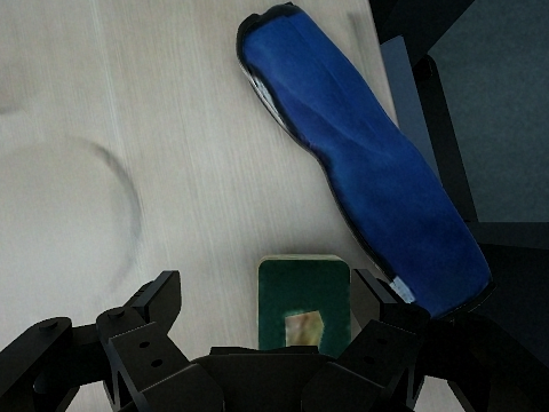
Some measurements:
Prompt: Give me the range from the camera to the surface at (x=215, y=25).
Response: 255mm

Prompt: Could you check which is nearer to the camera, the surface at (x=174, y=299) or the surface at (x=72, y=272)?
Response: the surface at (x=174, y=299)

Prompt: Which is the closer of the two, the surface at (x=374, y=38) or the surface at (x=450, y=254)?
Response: the surface at (x=450, y=254)

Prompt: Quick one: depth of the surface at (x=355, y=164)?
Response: 234mm

